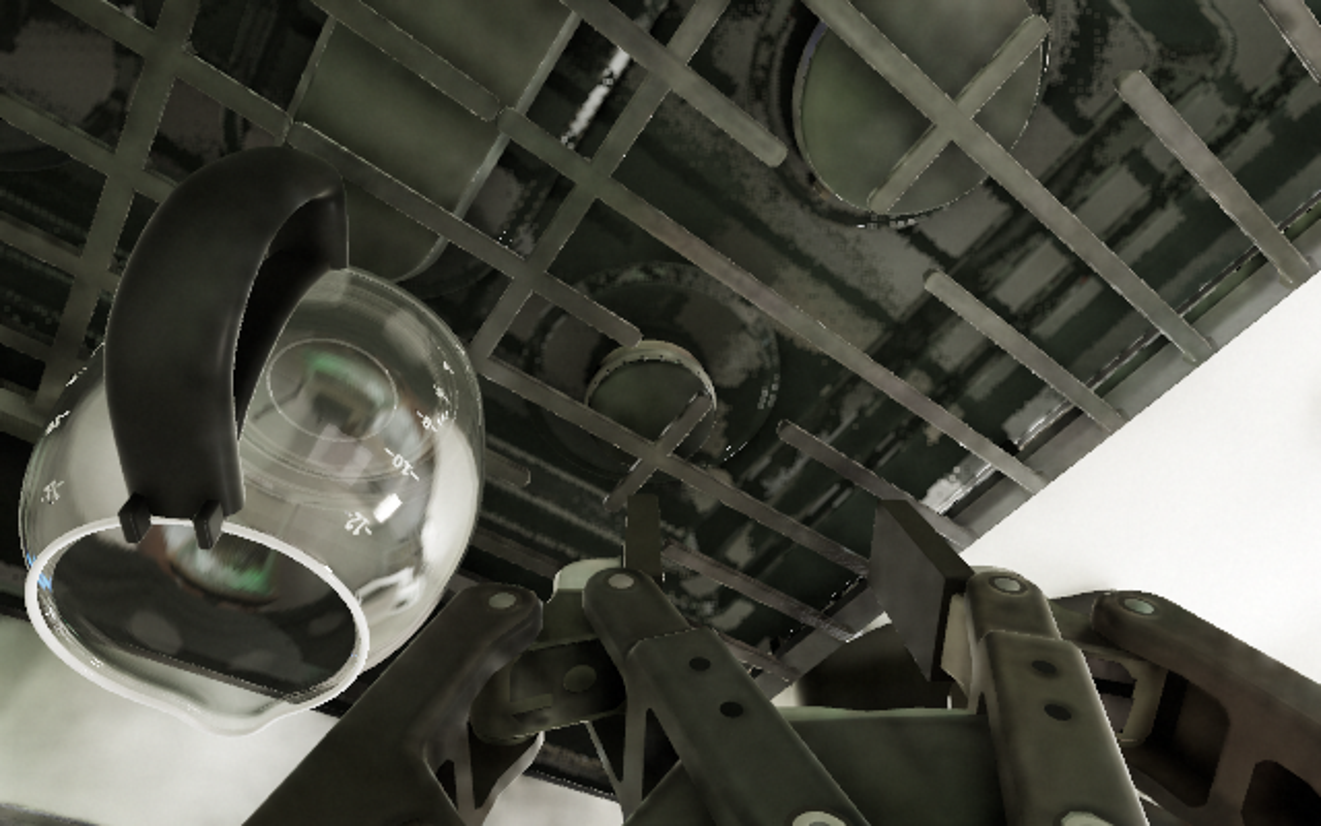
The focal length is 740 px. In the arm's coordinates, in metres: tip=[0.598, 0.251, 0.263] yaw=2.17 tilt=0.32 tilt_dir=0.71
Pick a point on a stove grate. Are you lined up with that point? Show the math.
Stove grate: at (667, 65)
Where the gripper would land: (689, 242)
Gap right in the image: about -0.012 m
Gap up in the image: about 0.069 m
Image right, in the arm's axes = (cos(yaw), sin(yaw)) = (cos(2.17), sin(2.17)) = (-0.564, 0.826)
Image up, in the arm's axes = (-sin(yaw), cos(yaw)) = (-0.826, -0.564)
Move = gap right * image right + gap up * image up = -0.012 * (-0.564, 0.826) + 0.069 * (-0.826, -0.564) = (-0.050, -0.049) m
Target = tip + move = (0.598, 0.251) + (-0.050, -0.049) = (0.548, 0.202) m
Distance to move = sqrt((-0.050)^2 + (-0.049)^2) = 0.070 m
Lined up (within 0.02 m)? 0.070 >= 0.02, so no
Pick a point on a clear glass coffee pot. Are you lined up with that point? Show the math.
Clear glass coffee pot: at (329, 490)
Where the gripper would land: (689, 242)
Gap right in the image: about -0.119 m
Gap up in the image: about -0.033 m
Image right, in the arm's axes = (cos(yaw), sin(yaw)) = (cos(2.17), sin(2.17)) = (-0.564, 0.826)
Image up, in the arm's axes = (-sin(yaw), cos(yaw)) = (-0.826, -0.564)
Move = gap right * image right + gap up * image up = -0.119 * (-0.564, 0.826) + (-0.033) * (-0.826, -0.564) = (0.094, -0.080) m
Target = tip + move = (0.598, 0.251) + (0.094, -0.080) = (0.692, 0.171) m
Distance to move = sqrt(0.094^2 + (-0.080)^2) = 0.123 m
Lined up (within 0.02 m)? 0.123 >= 0.02, so no
